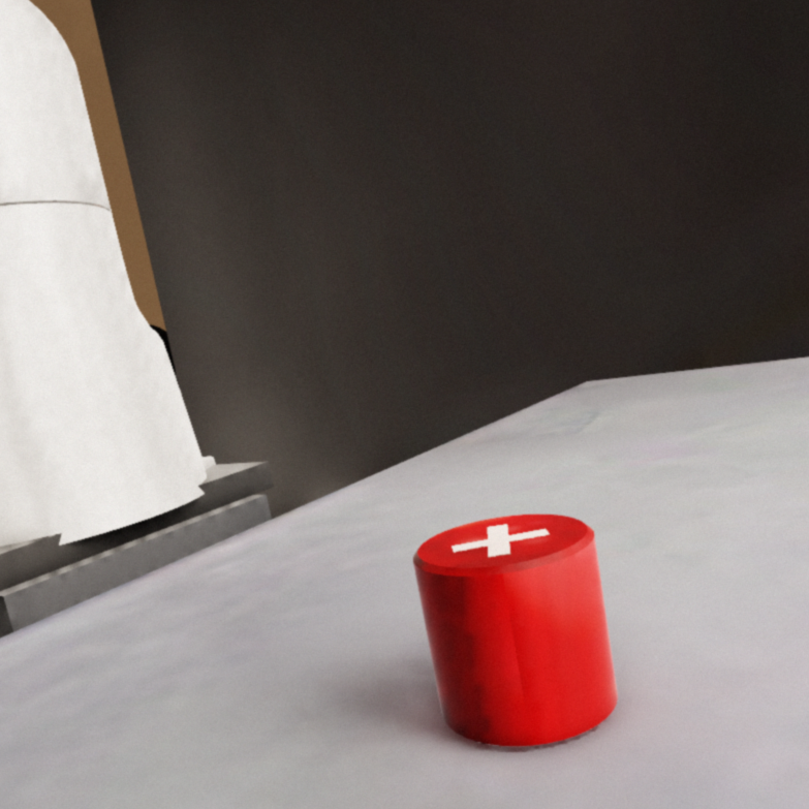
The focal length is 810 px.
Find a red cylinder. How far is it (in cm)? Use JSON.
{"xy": [541, 605], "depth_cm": 12.4}
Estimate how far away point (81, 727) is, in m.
0.170
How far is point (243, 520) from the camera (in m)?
0.396
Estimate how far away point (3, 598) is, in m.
0.305
